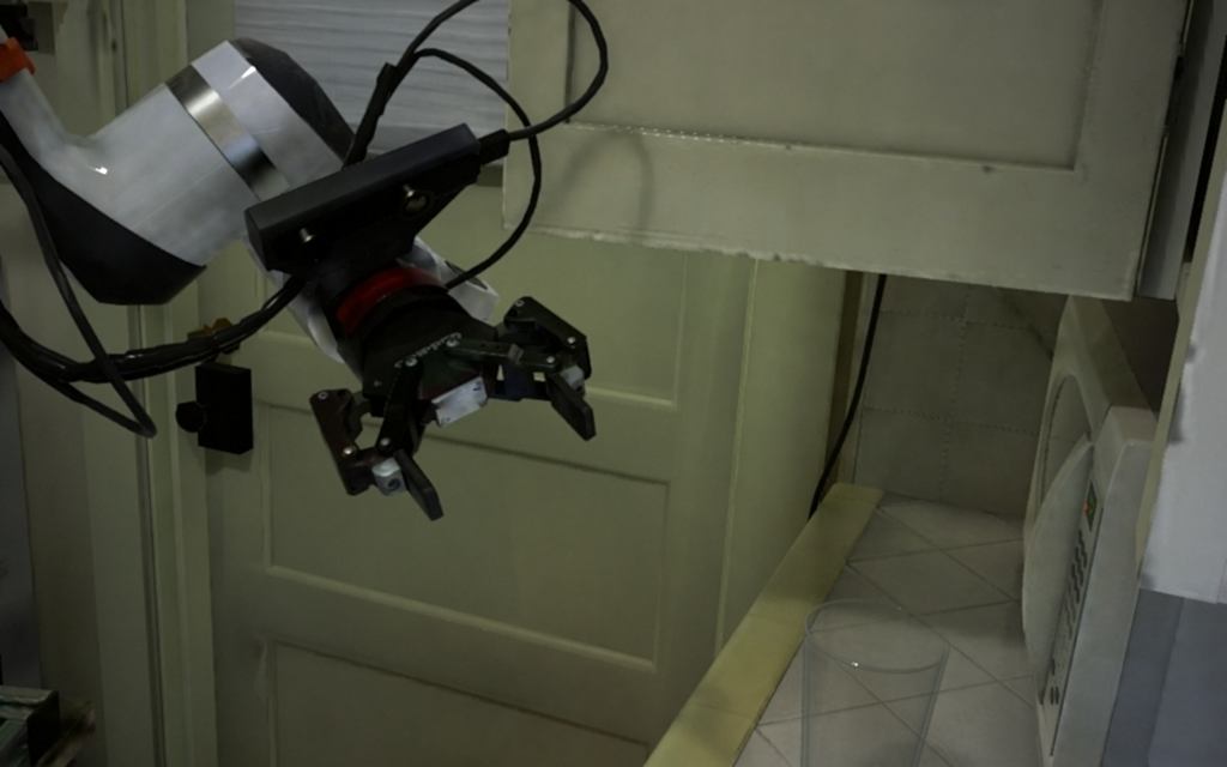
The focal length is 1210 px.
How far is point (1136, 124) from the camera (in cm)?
67.7
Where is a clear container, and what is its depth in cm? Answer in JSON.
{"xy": [886, 686], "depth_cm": 68.8}
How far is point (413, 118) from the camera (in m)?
1.531
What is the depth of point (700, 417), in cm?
150.2
